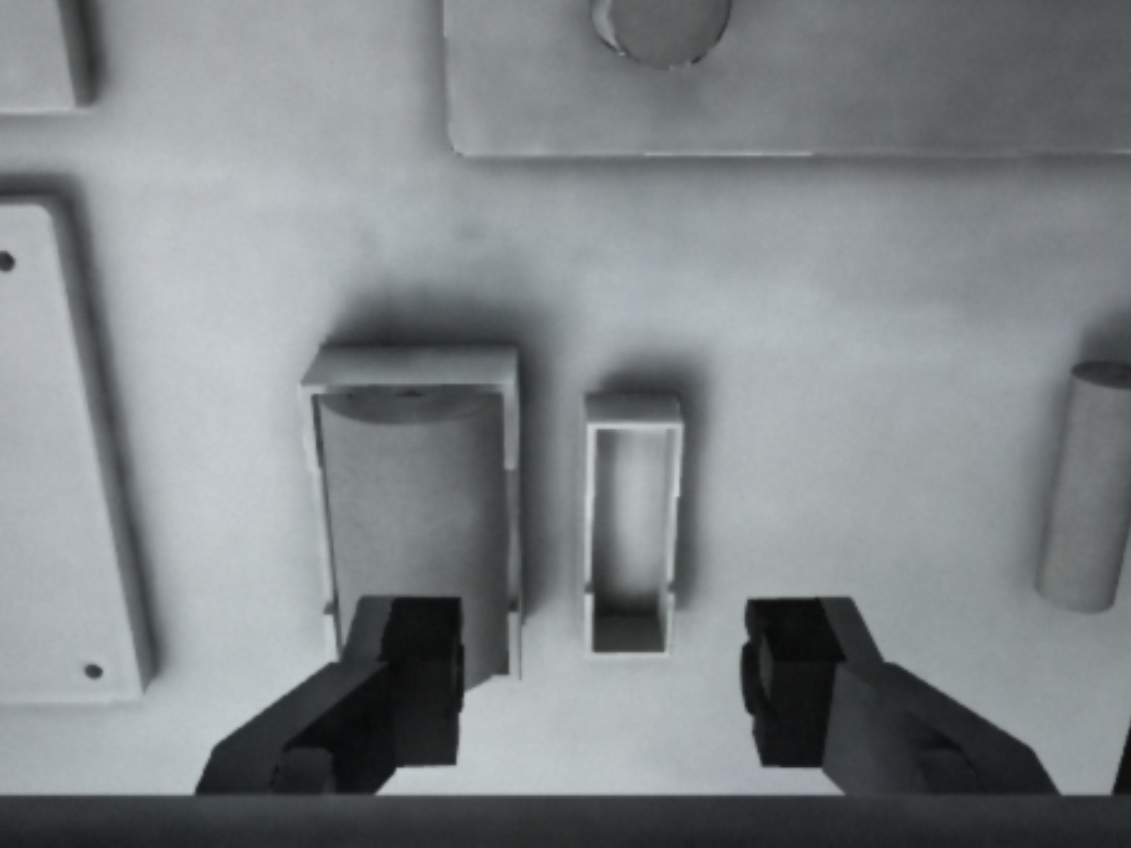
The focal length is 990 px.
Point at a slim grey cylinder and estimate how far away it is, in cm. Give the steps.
Location: (1099, 503)
Edges: (1068, 611), (1118, 362)
Apparent size = √((1118 - 1068)² + (611 - 362)²) = 254 px
Physical size ≈ 5.2 cm
Depth = focal length × physical size / apparent size = 990 × 5.2 / 254 = 20.3 cm
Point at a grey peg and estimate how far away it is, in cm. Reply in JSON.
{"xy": [670, 28], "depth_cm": 12.8}
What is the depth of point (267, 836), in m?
0.090
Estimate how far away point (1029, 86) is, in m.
0.165
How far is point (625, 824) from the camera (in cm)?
9.2
